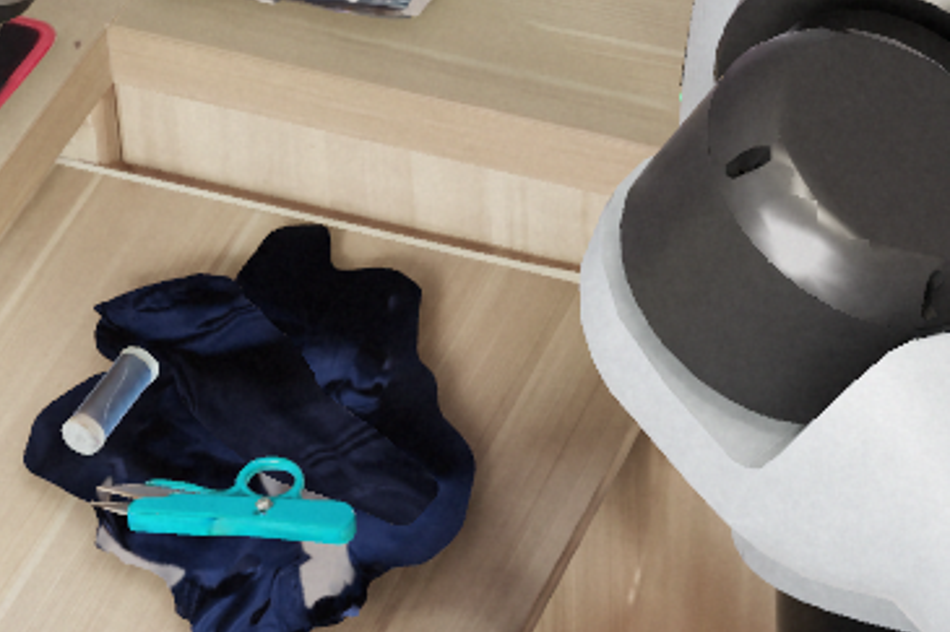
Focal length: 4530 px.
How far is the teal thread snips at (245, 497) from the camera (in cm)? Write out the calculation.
Real size ≈ 11.6 cm
Edges: (96, 487), (348, 504)
Size in pixels = √((348 − 96)² + (504 − 487)²) = 253 px
Distance from the camera = focal length × real size ÷ size in pixels = 4530 × 11.6 ÷ 253 = 207.7 cm
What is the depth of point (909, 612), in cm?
131.6
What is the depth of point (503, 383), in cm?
211.5
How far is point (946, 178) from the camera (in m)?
1.294
